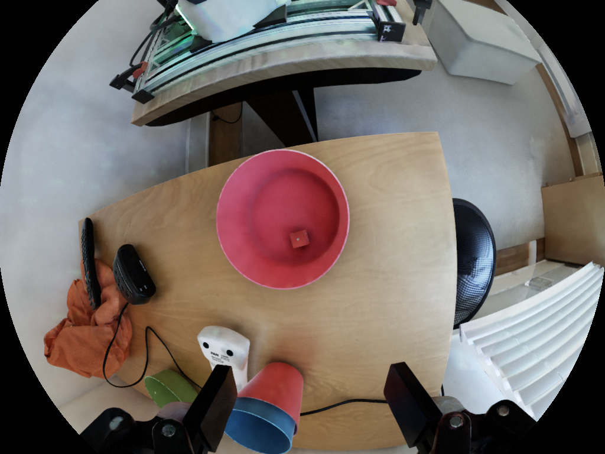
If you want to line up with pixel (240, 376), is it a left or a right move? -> Left
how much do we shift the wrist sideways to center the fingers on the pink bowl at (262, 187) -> 47 mm left
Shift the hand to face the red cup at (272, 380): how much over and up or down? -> 35 mm left, 92 mm down
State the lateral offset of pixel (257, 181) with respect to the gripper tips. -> 51 mm left
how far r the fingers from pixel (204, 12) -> About 401 mm
